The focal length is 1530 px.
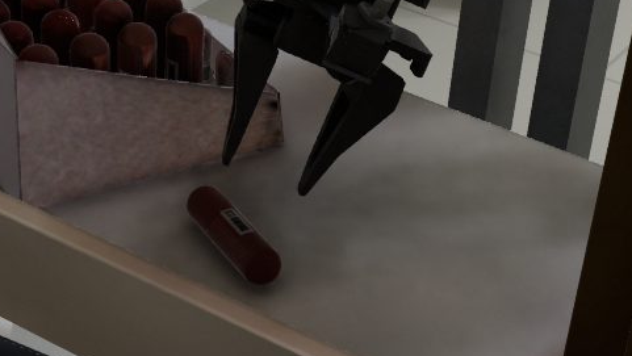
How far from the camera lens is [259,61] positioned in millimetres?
783

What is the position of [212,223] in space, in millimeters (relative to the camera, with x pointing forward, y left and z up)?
(814, 55, -24)

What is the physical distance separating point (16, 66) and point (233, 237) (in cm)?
14.2

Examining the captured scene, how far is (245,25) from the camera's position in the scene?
0.798m

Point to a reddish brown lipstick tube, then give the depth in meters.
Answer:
(243, 256), 0.790 meters

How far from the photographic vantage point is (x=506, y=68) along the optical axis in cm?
159.9

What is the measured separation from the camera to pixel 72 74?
2.670ft

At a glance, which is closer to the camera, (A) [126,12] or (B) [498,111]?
(A) [126,12]

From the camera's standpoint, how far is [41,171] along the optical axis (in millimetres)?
833

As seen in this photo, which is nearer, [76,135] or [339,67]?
[339,67]

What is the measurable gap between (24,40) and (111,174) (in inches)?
3.45

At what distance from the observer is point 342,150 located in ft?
2.665

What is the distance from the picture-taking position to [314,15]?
77.9cm

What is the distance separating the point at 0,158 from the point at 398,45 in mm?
232

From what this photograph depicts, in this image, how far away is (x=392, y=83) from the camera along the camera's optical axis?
0.792 metres

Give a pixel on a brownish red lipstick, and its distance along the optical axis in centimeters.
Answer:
(189,36), 86.5 centimeters

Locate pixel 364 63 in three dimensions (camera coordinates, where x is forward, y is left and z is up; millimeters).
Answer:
(718, -23, 54)

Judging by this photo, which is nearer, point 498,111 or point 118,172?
point 118,172

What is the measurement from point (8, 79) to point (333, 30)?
0.612ft
